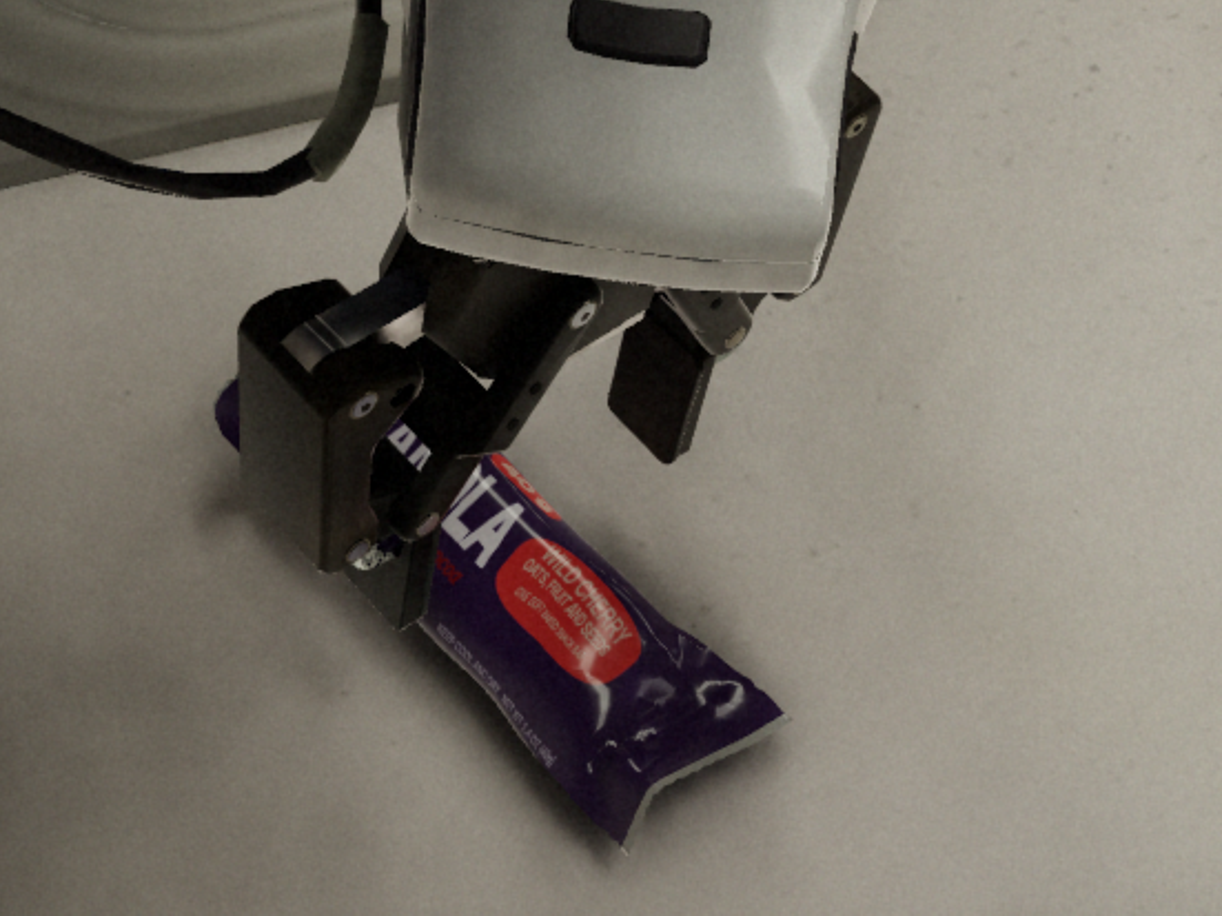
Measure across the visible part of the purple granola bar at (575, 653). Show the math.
True size ≈ 4.0 cm
Endpoints: (510, 723), (636, 589)
Size in the image = √((636 − 510)² + (723 − 589)²) = 184 px
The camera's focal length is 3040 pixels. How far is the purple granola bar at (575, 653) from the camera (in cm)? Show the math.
Distance from the camera = focal length × true size / size in the image = 3040 × 4.0 / 184 = 66.1 cm
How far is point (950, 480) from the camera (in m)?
0.703
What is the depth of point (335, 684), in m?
0.667
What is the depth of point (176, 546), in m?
0.684
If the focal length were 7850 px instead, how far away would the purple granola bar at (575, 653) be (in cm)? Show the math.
Distance from the camera = focal length × true size / size in the image = 7850 × 4.0 / 184 = 170.7 cm
